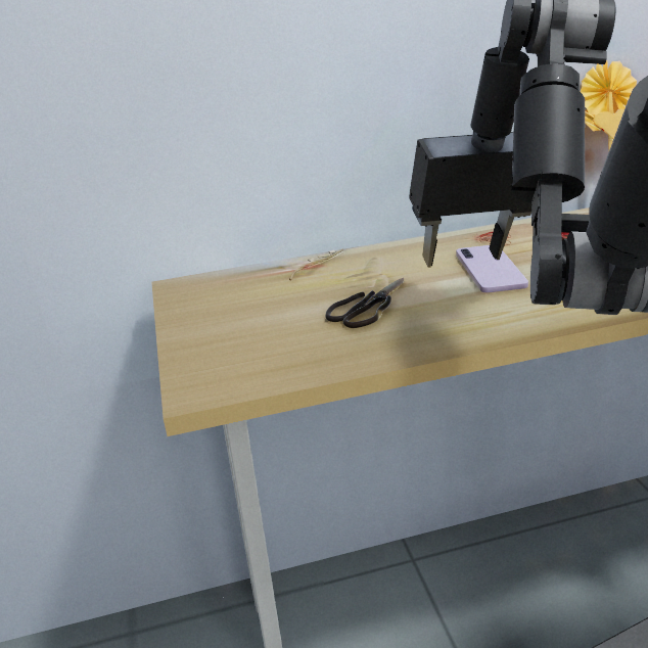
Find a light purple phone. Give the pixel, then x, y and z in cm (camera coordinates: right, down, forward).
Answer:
(496, 271), at (25.5, -7.8, 103.2)

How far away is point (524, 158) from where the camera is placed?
0.647 m

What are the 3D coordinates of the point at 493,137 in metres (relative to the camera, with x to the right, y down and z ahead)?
(0.189, -0.208, 0.776)

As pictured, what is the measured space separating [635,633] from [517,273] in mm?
524

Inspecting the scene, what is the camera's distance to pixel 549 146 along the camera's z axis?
0.636 metres

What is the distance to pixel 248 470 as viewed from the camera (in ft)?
3.404

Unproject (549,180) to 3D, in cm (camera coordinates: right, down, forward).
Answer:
(20.6, -13.1, 63.4)

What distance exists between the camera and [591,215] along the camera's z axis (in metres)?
0.544

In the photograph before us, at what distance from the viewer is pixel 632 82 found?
3.901 feet

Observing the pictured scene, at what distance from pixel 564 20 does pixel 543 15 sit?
2.1 cm

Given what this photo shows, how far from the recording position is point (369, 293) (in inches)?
39.46

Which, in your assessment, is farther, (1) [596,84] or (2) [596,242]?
(1) [596,84]

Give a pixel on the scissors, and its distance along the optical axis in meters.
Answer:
(350,316), 0.948 meters

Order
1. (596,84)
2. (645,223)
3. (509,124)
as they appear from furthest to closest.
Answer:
(596,84)
(509,124)
(645,223)

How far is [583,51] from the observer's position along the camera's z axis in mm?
692

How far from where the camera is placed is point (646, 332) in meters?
0.908

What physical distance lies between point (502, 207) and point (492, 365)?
0.194 metres

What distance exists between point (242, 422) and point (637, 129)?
692 millimetres
